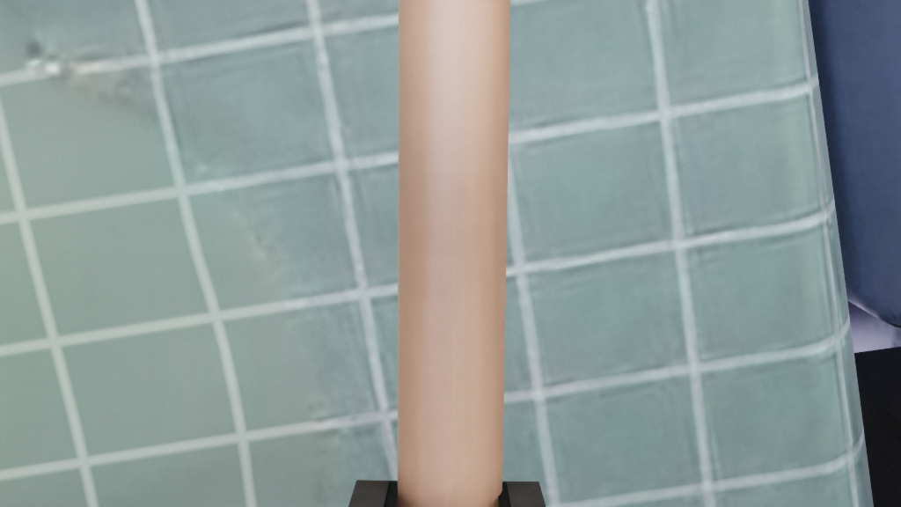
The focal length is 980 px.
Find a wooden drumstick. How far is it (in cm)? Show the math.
Pixel: (434, 181)
Opposite edges: (397, 253), (506, 253)
Apparent span = 506 - 397 = 109 px
Physical span ≈ 1.6 cm
Depth = focal length × physical span / apparent span = 980 × 1.6 / 109 = 14.4 cm
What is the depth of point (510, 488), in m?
0.147
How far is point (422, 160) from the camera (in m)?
0.134
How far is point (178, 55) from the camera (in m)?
0.283
